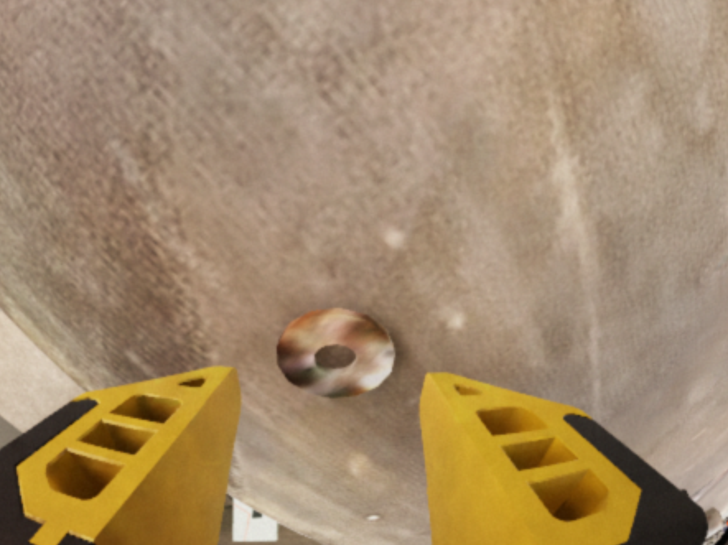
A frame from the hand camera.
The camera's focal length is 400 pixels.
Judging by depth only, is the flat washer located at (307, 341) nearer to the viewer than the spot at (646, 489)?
No

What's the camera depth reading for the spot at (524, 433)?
6.3 cm

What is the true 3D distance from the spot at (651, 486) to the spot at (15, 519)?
8.3 cm

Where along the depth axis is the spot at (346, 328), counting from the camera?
9.6 cm

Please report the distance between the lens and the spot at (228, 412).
8.6 cm

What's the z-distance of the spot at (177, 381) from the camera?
7.8 cm

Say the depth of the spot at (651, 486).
4.3 cm

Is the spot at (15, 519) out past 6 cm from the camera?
No

